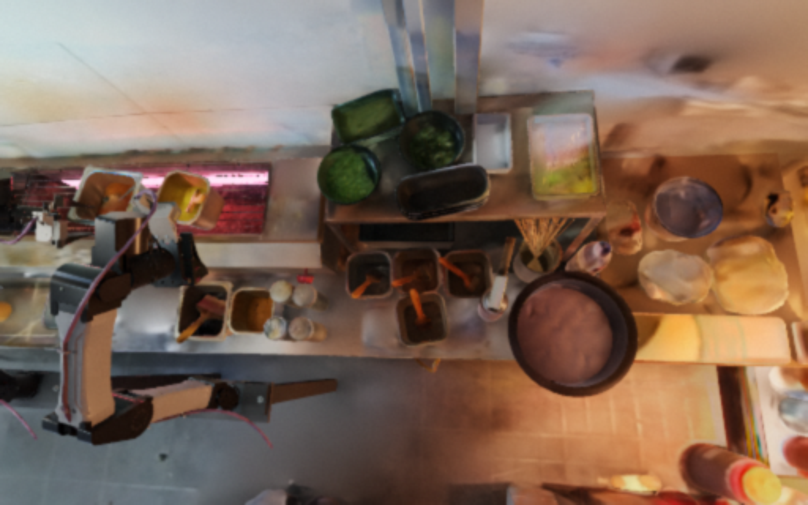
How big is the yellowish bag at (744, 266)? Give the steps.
Real size: about 21.0 cm
Edge pixels: (737, 235), (757, 313)
Size in pixels = sqrt((757 - 737)^2 + (313 - 235)^2) = 81 px
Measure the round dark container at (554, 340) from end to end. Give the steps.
Real size: about 30.2 cm
Edge pixels: (508, 333), (637, 333)
Size in pixels = 637 - 508 = 129 px
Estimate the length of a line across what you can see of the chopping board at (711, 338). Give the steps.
Real size: about 12.0 cm
Edge pixels: (711, 362), (712, 315)
Size in pixels = sqrt((712 - 711)^2 + (362 - 315)^2) = 47 px
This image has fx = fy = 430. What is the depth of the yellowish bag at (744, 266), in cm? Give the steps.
Depth = focal length * real size / size in pixels = 430 * 21.0 / 81 = 111.5 cm
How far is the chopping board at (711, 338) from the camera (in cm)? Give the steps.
Depth = focal length * real size / size in pixels = 430 * 12.0 / 47 = 109.8 cm
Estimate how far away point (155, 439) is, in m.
2.037
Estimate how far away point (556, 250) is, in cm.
112.2
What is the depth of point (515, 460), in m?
1.823
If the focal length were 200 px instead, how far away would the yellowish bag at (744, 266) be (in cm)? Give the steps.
Depth = focal length * real size / size in pixels = 200 * 21.0 / 81 = 51.9 cm
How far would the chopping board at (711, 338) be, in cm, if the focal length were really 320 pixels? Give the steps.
Depth = focal length * real size / size in pixels = 320 * 12.0 / 47 = 81.7 cm
